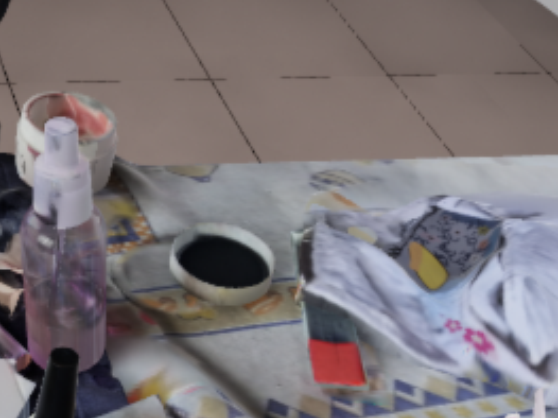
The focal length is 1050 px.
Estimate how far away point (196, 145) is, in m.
2.117
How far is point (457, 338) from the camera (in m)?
0.615
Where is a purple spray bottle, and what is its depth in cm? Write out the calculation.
Pixel: (56, 279)
Edge pixels: (23, 287), (106, 287)
Size in pixels = 106 - 23 = 83 px
Actual size ~ 4.1 cm
Distance from the camera = focal length * actual size / size in pixels = 1050 * 4.1 / 83 = 51.9 cm
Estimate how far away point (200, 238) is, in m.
0.662
